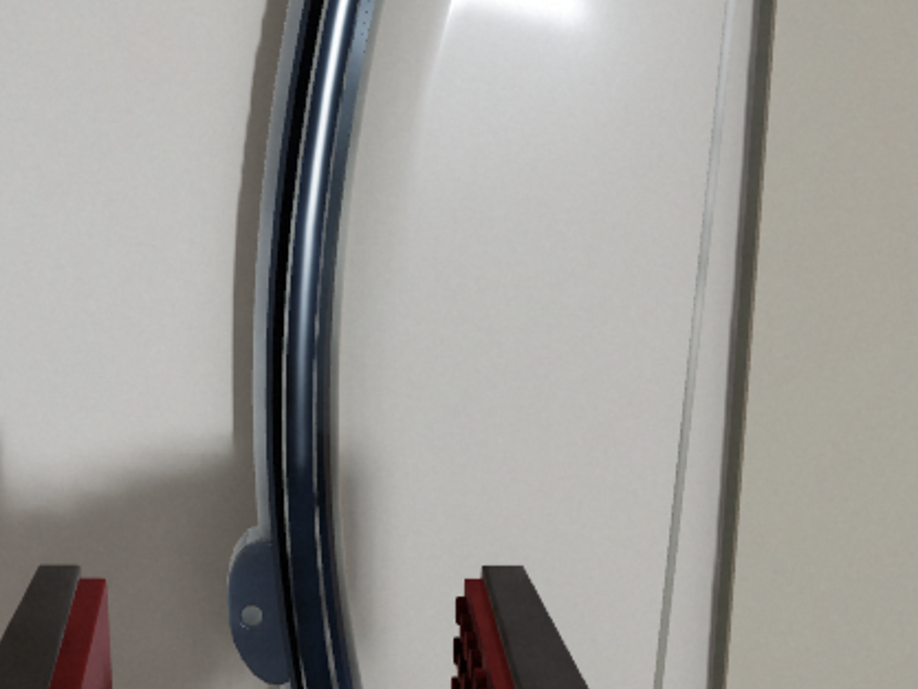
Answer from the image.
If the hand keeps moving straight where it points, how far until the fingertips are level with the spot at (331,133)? 6.2 centimetres
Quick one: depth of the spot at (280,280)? 21.9 centimetres
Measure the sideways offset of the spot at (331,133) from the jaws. right: 0.7 centimetres
